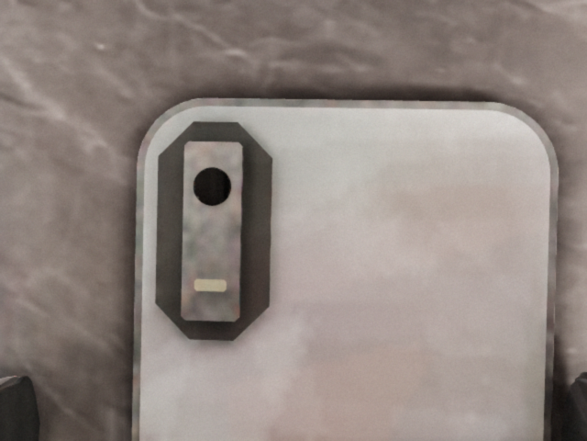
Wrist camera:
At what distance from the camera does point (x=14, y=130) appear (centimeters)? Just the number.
11
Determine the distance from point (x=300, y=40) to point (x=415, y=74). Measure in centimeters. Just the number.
2
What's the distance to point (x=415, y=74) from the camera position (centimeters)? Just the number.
10
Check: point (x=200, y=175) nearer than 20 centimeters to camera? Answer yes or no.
Yes
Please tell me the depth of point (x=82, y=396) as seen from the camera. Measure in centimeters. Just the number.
11
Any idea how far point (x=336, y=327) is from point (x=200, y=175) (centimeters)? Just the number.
3
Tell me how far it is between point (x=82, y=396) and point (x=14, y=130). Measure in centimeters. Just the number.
5
